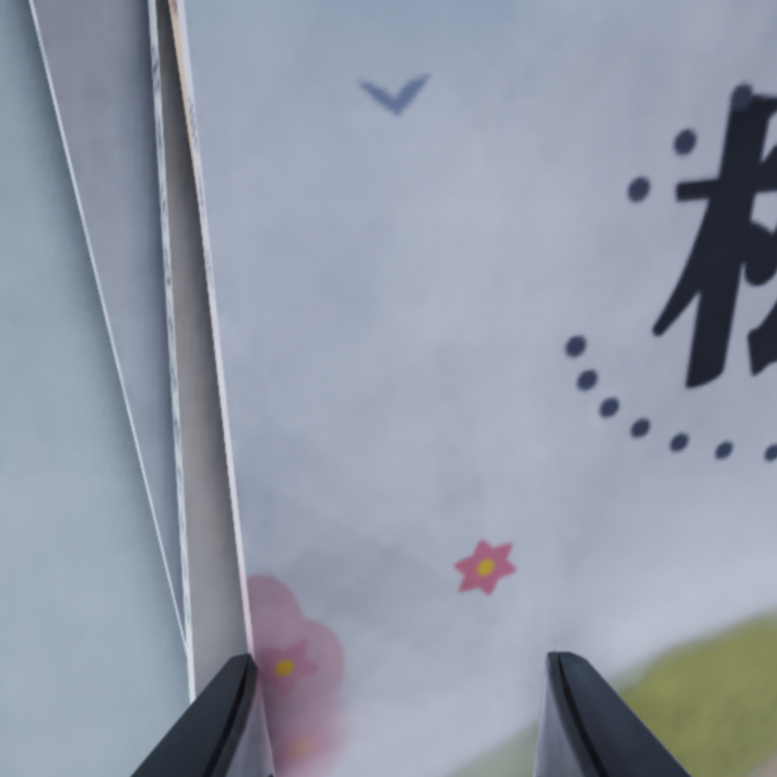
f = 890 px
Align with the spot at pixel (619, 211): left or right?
right
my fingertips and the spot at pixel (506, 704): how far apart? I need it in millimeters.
17
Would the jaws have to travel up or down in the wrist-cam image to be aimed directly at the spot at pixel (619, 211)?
up
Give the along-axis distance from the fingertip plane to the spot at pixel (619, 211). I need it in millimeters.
10
